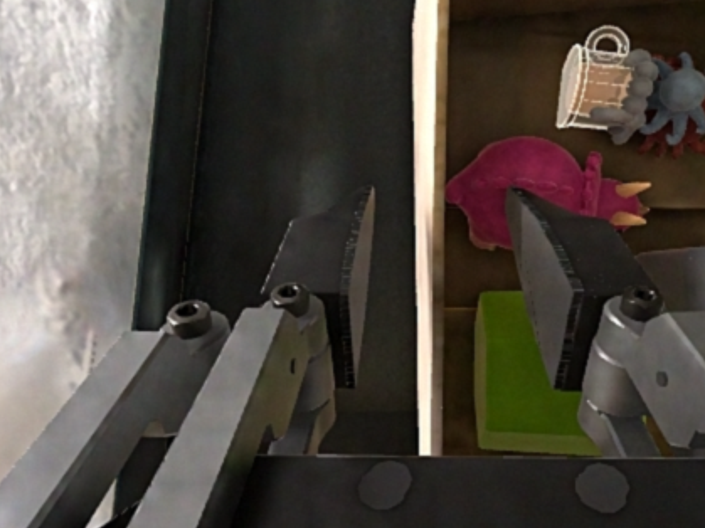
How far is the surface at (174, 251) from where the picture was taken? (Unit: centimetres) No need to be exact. 20 centimetres.
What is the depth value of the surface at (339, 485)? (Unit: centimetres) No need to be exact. 5 centimetres.
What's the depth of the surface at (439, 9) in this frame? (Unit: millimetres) 110 millimetres.
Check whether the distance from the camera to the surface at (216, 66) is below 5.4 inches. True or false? False.
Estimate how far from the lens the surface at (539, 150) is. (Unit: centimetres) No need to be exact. 16 centimetres.
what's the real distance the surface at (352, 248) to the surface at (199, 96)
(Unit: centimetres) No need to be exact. 15 centimetres.
